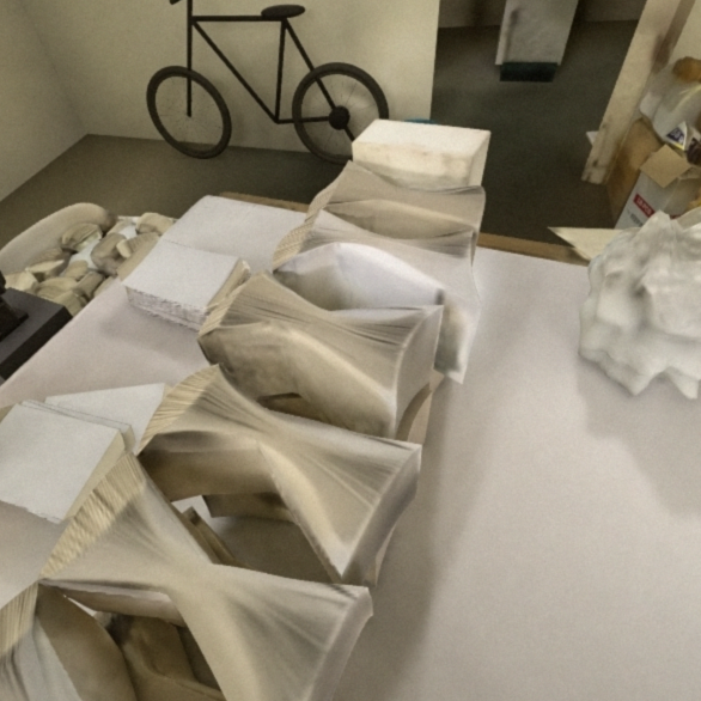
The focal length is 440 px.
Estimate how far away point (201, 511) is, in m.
0.47
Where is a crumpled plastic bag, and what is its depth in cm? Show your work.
Location: (644, 309)
Opposite edges: (676, 218), (676, 388)
Size in pixels = 388 − 218 = 170 px
True size ≈ 18.3 cm
Depth = focal length × true size / size in pixels = 440 × 18.3 / 170 = 47.4 cm
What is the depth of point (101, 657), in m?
0.28
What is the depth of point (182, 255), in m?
0.68
